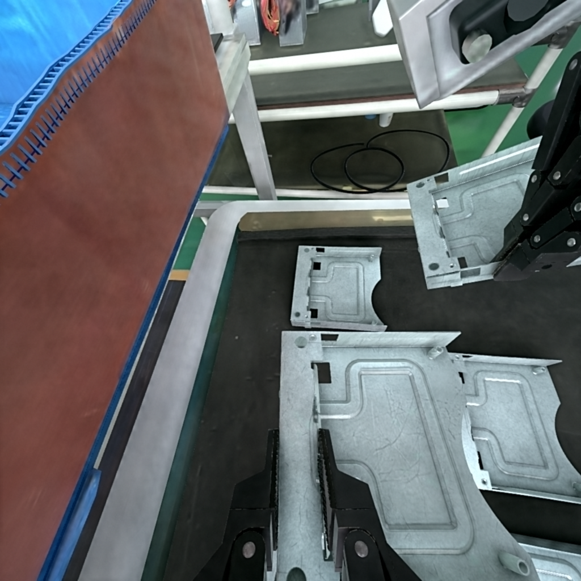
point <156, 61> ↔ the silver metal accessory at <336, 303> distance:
27.8 centimeters.
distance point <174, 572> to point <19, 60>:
43.7 centimeters.
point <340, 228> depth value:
37.3 centimeters.
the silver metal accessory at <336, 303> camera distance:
32.3 centimeters.
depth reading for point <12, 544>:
6.5 centimeters.
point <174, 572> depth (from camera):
21.8 centimeters.
